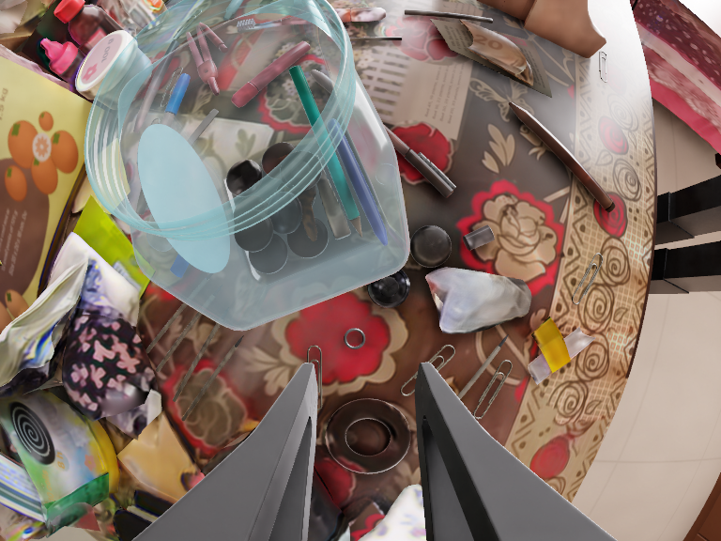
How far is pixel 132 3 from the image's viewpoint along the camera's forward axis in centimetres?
18.7

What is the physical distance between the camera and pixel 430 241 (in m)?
0.197

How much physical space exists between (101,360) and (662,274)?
2.160 feet

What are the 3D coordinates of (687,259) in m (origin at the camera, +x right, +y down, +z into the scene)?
(0.451, -0.015, 0.286)

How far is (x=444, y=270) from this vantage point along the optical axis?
200mm

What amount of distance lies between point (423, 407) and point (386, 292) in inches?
4.69

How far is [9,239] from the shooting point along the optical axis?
148 millimetres

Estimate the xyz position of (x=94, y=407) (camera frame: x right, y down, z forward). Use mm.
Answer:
(-207, 106, 177)

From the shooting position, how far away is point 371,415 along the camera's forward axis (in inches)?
7.51

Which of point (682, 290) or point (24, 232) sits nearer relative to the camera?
point (24, 232)

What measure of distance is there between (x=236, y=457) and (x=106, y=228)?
0.862 ft

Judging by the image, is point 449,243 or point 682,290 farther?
point 682,290

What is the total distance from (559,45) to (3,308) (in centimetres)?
55.0

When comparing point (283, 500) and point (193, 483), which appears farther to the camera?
point (193, 483)

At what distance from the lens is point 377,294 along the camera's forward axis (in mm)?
200

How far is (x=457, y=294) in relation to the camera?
197mm

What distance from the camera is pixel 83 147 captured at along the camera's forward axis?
20.1 cm

